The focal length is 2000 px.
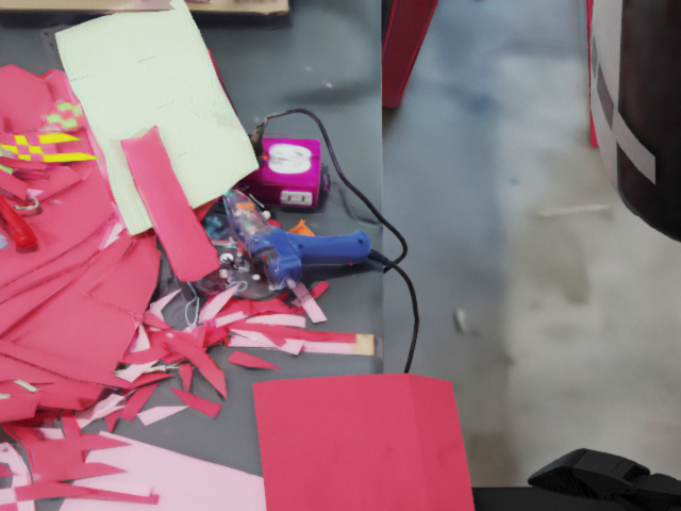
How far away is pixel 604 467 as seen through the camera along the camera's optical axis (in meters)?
1.465

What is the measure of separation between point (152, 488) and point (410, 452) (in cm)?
20.8

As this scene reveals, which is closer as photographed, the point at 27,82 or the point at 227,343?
the point at 227,343

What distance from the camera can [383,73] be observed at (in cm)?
297.6

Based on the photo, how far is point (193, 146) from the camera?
180.2cm

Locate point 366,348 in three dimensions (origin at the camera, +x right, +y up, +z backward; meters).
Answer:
(0.022, -0.078, -1.682)

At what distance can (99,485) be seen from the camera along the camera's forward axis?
155.9 centimetres

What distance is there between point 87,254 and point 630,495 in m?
0.536

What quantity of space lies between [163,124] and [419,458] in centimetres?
43.4

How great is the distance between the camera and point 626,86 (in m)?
1.283

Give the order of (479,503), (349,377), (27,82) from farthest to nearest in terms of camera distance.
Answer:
(479,503), (27,82), (349,377)

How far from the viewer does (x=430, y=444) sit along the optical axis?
1.614m

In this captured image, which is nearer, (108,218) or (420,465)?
(420,465)

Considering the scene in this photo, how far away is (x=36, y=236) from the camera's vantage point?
1.738m

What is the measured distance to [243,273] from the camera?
173.1cm

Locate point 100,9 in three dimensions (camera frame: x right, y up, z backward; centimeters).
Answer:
(-23.4, 24.1, -195.4)

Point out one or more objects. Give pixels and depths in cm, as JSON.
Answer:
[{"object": "red paper strip", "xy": [162, 188], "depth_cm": 176.8}, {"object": "loose paper scrap", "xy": [298, 318], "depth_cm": 170.0}, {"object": "green paper sheet", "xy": [114, 111], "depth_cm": 186.2}]

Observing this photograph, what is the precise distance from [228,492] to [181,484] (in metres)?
0.037
